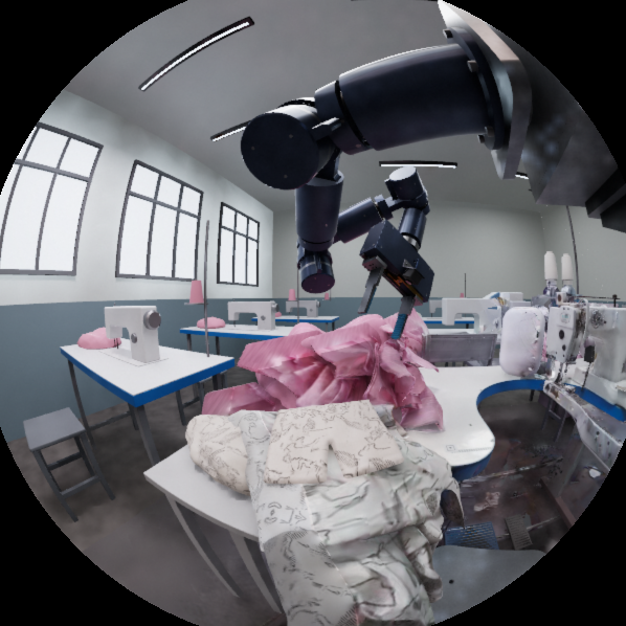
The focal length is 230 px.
What's the range from the camera to point (325, 286)?
50.7 cm or so.

In this image, which is closer: the white rounded block seen at (515, 333) or the white sewing machine seen at (560, 336)?
The white sewing machine is closer to the camera.

Distance between the cream patterned garment seen at (292, 446) and the white rounded block seen at (515, 333) please
Roughly 75.9 cm.

